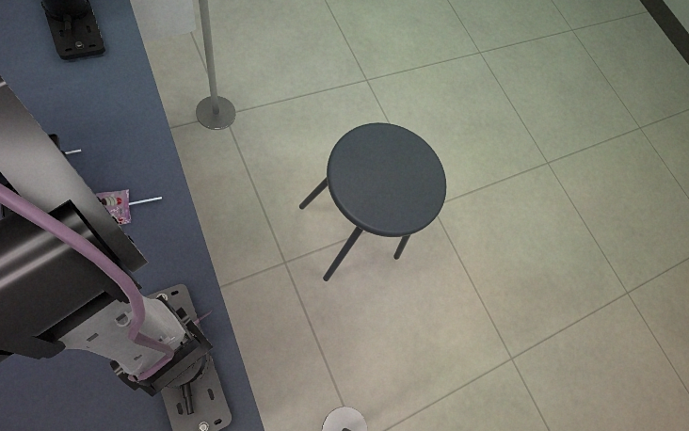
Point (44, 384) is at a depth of 53 centimetres.
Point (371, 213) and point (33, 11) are 75 centimetres apart.
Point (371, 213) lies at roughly 103 centimetres from the camera.
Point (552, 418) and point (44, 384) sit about 147 centimetres from each other.
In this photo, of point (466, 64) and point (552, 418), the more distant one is point (466, 64).
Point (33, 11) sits 71 centimetres from the camera.
